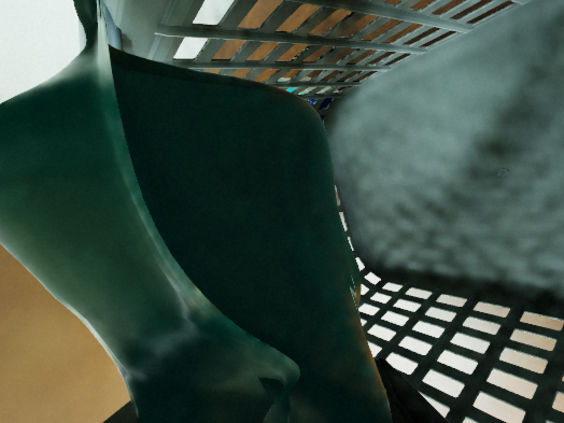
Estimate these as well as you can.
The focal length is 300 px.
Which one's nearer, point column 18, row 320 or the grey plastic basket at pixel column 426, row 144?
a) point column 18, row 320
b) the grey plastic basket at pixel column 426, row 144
b)
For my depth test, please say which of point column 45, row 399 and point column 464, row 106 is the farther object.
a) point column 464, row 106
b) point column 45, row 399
b)
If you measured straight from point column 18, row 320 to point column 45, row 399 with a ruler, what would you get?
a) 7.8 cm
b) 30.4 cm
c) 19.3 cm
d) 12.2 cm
c)
